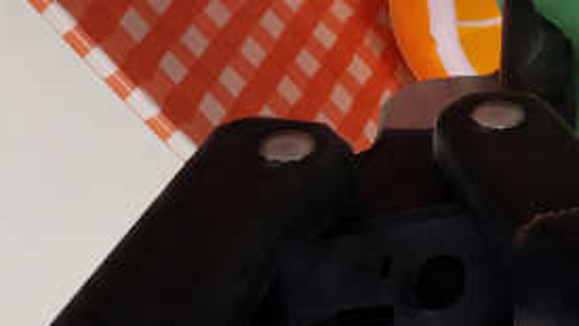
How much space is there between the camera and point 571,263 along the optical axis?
0.308 ft

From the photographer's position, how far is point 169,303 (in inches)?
3.93

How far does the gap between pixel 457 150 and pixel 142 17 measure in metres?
0.149

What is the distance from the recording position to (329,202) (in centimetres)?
11.4

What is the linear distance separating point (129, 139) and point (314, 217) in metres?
0.263

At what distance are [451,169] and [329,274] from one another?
14 millimetres

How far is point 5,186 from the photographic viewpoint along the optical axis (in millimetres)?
385

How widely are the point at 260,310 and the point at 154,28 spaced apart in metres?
0.143

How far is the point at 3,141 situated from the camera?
1.241 feet

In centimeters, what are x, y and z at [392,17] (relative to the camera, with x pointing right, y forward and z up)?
(2.3, 30.0, 3.2)

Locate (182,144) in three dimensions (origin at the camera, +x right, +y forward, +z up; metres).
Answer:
(-0.019, 0.253, 0.003)

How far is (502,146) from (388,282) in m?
0.016

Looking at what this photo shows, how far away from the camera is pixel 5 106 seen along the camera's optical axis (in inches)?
14.67

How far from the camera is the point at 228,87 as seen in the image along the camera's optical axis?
26.5 centimetres

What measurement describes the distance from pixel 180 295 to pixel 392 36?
0.215m

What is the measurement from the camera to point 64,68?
0.364 meters

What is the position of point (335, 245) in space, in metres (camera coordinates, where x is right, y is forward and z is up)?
(0.004, 0.117, -0.007)

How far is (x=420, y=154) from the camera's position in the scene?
0.126 metres
